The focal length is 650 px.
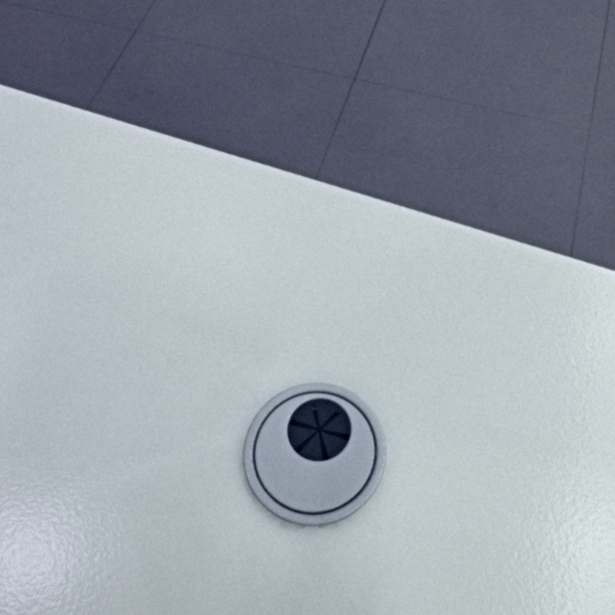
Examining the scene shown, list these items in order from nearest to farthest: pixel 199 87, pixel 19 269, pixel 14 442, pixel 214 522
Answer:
pixel 214 522 → pixel 14 442 → pixel 19 269 → pixel 199 87

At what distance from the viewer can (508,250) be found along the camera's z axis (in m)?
0.313

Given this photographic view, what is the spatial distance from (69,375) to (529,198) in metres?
1.079

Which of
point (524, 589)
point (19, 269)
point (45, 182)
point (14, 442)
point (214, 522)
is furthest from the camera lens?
point (45, 182)

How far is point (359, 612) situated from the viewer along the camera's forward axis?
0.815ft

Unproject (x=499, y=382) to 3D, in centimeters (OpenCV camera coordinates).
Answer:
(8.6, 3.3, 28.4)

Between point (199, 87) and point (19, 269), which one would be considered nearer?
point (19, 269)

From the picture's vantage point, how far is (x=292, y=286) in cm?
31.2

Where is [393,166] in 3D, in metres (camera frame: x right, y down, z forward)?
(0.171, -0.277, 1.260)

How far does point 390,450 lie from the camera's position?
0.274 meters

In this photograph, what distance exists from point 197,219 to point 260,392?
9.7 centimetres

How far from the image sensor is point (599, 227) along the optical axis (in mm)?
1169

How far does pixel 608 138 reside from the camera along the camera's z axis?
4.130 ft

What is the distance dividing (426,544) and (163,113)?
4.092 feet

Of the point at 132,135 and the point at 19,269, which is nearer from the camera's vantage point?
the point at 19,269

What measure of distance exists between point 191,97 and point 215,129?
0.339 feet

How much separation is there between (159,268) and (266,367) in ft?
0.244

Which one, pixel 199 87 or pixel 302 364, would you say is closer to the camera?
pixel 302 364

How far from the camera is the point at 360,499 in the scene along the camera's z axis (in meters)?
0.264

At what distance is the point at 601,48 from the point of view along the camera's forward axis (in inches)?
53.84

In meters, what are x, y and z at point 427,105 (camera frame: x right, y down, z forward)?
(0.252, -0.421, 1.324)

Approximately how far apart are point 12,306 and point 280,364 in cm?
12.9

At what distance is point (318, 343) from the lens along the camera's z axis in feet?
0.978
